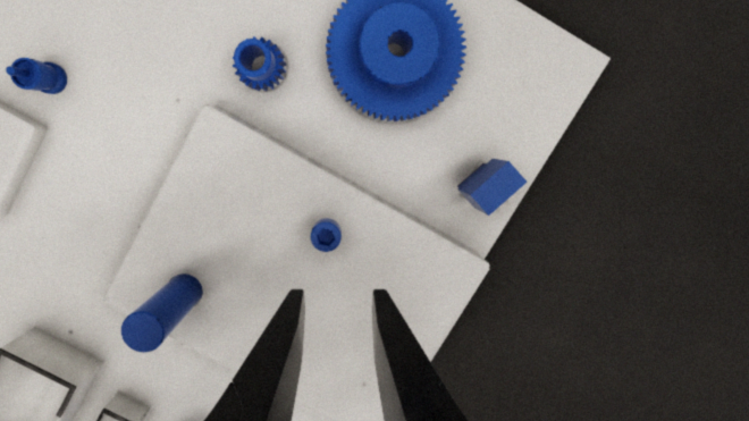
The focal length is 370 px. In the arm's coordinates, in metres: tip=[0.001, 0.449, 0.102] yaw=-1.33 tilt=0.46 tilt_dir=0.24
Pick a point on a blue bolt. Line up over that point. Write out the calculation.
Blue bolt: pixel (323, 230)
Spot straight below the gripper: (339, 250)
Offset right in the picture ≈ -0.007 m
Offset up in the picture ≈ 0.012 m
Picture right, in the arm's axes = (cos(yaw), sin(yaw)) = (cos(-1.33), sin(-1.33)) = (0.238, -0.971)
Picture up, in the arm's axes = (-sin(yaw), cos(yaw)) = (0.971, 0.238)
Move = offset right × picture right + offset up × picture up = -0.007 × (0.238, -0.971) + 0.012 × (0.971, 0.238) = (0.010, 0.010) m
Target = tip + move = (0.001, 0.449) + (0.010, 0.010) = (0.011, 0.459) m
Length of the move = √(0.010² + 0.010²) = 0.014 m
Already lined up (within 0.02 m)? 0.014 < 0.02, so yes
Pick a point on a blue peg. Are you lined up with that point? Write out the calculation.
Blue peg: pixel (176, 299)
Spot straight below the gripper: (339, 250)
Offset right in the picture ≈ -0.067 m
Offset up in the picture ≈ -0.014 m
Picture right, in the arm's axes = (cos(yaw), sin(yaw)) = (cos(-1.33), sin(-1.33)) = (0.238, -0.971)
Picture up, in the arm's axes = (-sin(yaw), cos(yaw)) = (0.971, 0.238)
Move = offset right × picture right + offset up × picture up = -0.067 × (0.238, -0.971) + (-0.014) × (0.971, 0.238) = (-0.030, 0.062) m
Target = tip + move = (0.001, 0.449) + (-0.030, 0.062) = (-0.029, 0.511) m
Length of the move = √((-0.030)² + 0.062²) = 0.069 m
Lined up (within 0.02 m)? 0.069 ≥ 0.02, so no
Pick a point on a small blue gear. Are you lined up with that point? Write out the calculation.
Small blue gear: pixel (271, 57)
Spot straight below the gripper: (339, 250)
Offset right in the picture ≈ -0.028 m
Offset up in the picture ≈ 0.085 m
Picture right, in the arm's axes = (cos(yaw), sin(yaw)) = (cos(-1.33), sin(-1.33)) = (0.238, -0.971)
Picture up, in the arm's axes = (-sin(yaw), cos(yaw)) = (0.971, 0.238)
Move = offset right × picture right + offset up × picture up = -0.028 × (0.238, -0.971) + 0.085 × (0.971, 0.238) = (0.076, 0.047) m
Target = tip + move = (0.001, 0.449) + (0.076, 0.047) = (0.077, 0.496) m
Length of the move = √(0.076² + 0.047²) = 0.089 m
Lined up (within 0.02 m)? 0.089 ≥ 0.02, so no
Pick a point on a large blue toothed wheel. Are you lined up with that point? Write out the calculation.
Large blue toothed wheel: pixel (437, 68)
Spot straight below the gripper: (339, 250)
Offset right in the picture ≈ 0.044 m
Offset up in the picture ≈ 0.082 m
Picture right, in the arm's axes = (cos(yaw), sin(yaw)) = (cos(-1.33), sin(-1.33)) = (0.238, -0.971)
Picture up, in the arm's axes = (-sin(yaw), cos(yaw)) = (0.971, 0.238)
Move = offset right × picture right + offset up × picture up = 0.044 × (0.238, -0.971) + 0.082 × (0.971, 0.238) = (0.090, -0.023) m
Target = tip + move = (0.001, 0.449) + (0.090, -0.023) = (0.091, 0.426) m
Length of the move = √(0.090² + (-0.023)²) = 0.093 m
Lined up (within 0.02 m)? 0.093 ≥ 0.02, so no
